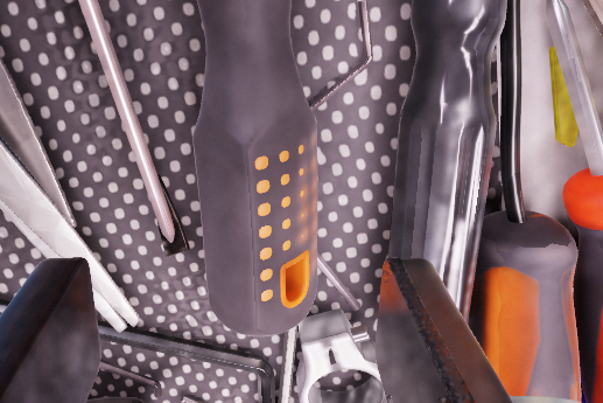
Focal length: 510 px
In the eye-in-hand camera, the up/down gap between the gripper's aim and the loose hex key located at (369, 55) is 29 millimeters up.
The off-center distance of the spot at pixel (105, 180) from the gripper centerline is 42 millimeters left.
From the fingertips, the distance to the black handled screwdriver located at (450, 194) comes to 66 millimeters.
The blue scissors located at (19, 200) have a depth from the camera of 139 millimeters.
Along the tool axis, the spot at pixel (583, 252) sits beyond the tool tip by 52 millimeters.
In the gripper's forward direction, the gap from the tips to the loose hex key located at (369, 55) measures 63 millimeters.
The scene depth at the spot at pixel (105, 180) is 150 millimeters.
